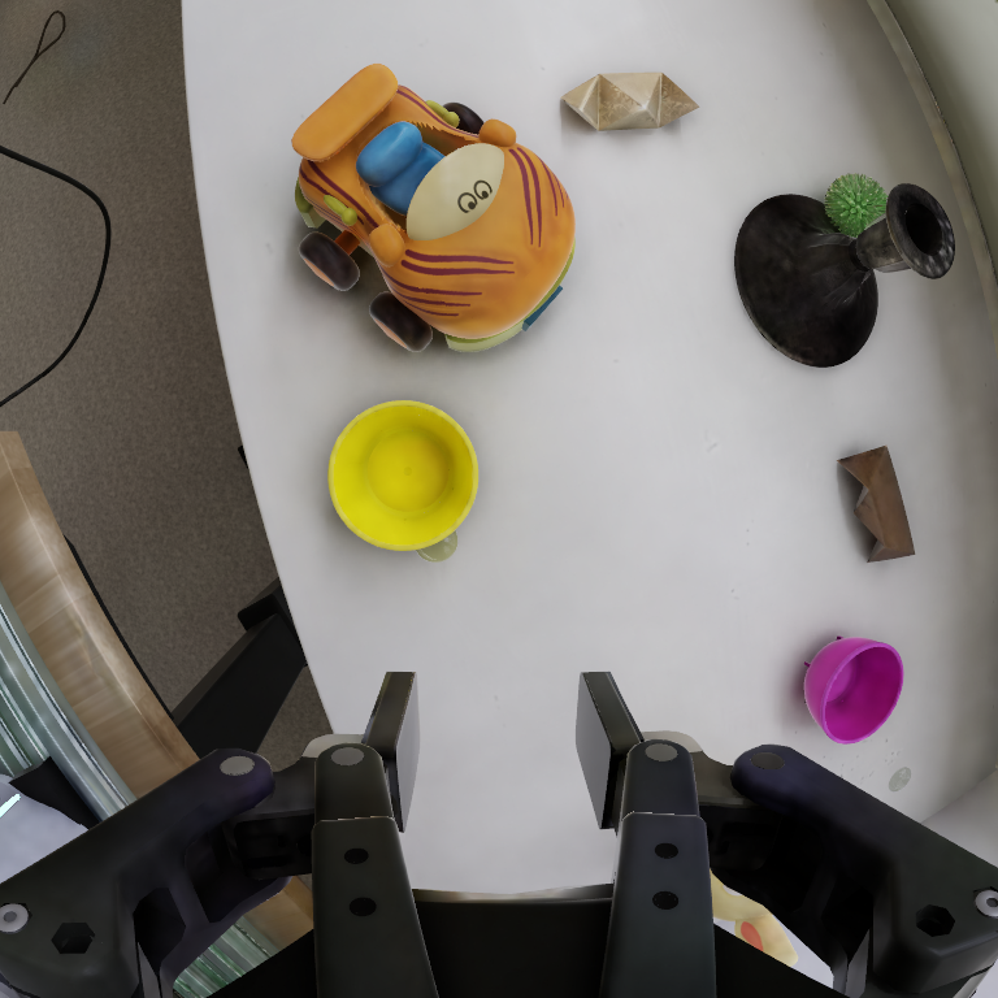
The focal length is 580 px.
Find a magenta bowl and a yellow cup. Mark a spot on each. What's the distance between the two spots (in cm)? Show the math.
Magenta bowl: pixel (863, 697), depth ≈ 27.3 cm
Yellow cup: pixel (382, 460), depth ≈ 25.2 cm
Difference in the image plane ≈ 29.5 cm
Depth difference = 27.3 − 25.2 = 2.1 cm
Total distance = √(difference in the image plane² + depth difference²) = √(29.5² + 2.1²) = 29.6 cm
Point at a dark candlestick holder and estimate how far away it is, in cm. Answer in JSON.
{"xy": [799, 280], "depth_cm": 23.9}
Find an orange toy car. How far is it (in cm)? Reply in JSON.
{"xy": [394, 196], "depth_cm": 20.0}
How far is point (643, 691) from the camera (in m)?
0.275
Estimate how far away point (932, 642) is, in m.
0.286
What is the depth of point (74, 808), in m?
0.294
